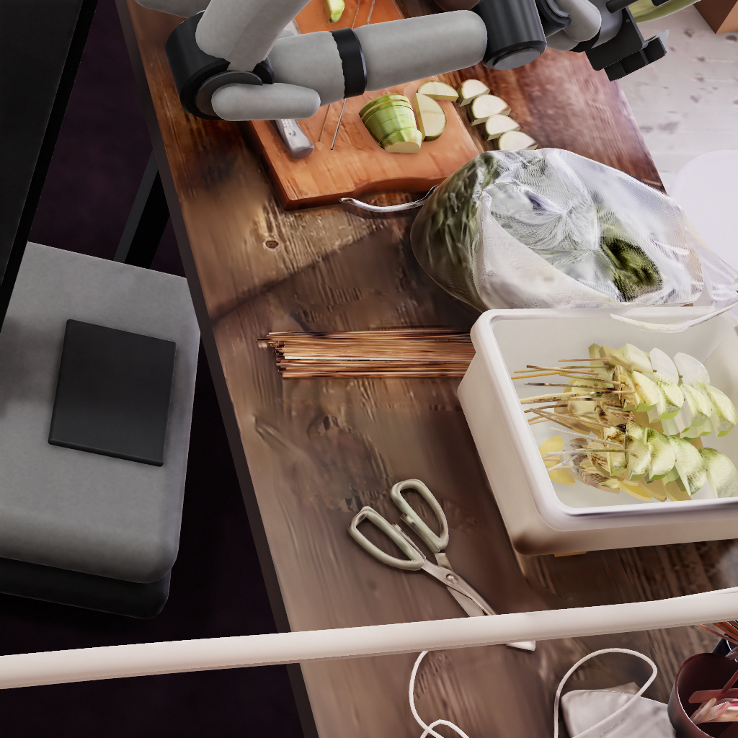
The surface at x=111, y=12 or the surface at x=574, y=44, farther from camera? I think the surface at x=111, y=12.
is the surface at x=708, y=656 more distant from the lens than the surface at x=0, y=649 No.
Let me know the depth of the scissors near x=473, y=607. Close to 1.82 m.
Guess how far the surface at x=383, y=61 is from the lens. The camera is 1.77 m from the surface at x=383, y=61.
